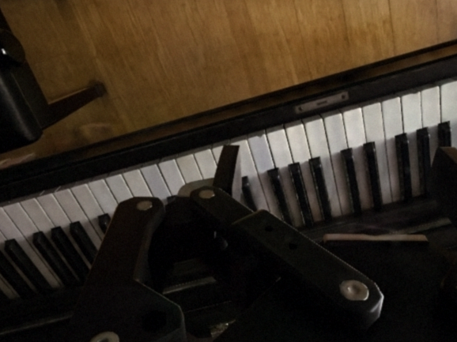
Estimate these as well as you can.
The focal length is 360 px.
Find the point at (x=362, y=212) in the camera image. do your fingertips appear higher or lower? higher
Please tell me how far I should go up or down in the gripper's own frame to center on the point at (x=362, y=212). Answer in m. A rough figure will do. down: 0.21 metres
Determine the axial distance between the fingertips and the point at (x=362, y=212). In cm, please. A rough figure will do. 25 centimetres
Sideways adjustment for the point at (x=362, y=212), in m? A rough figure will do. right: 0.10 metres
